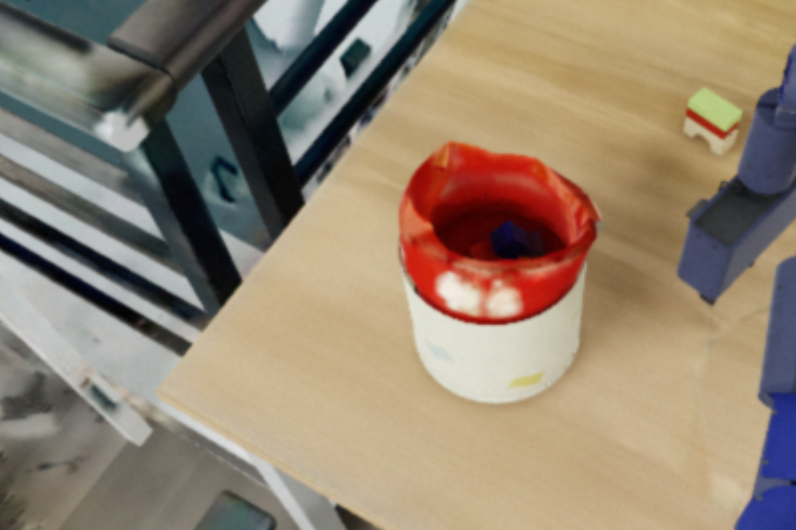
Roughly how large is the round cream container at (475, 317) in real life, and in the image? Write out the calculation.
Actual size: about 27.2 cm
Edge pixels: (464, 397), (512, 153)
Size in the image = sqrt((512 - 464)^2 + (397 - 153)^2) = 249 px
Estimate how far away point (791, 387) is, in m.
0.56
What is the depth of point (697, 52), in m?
1.27
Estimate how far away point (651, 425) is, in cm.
98.9
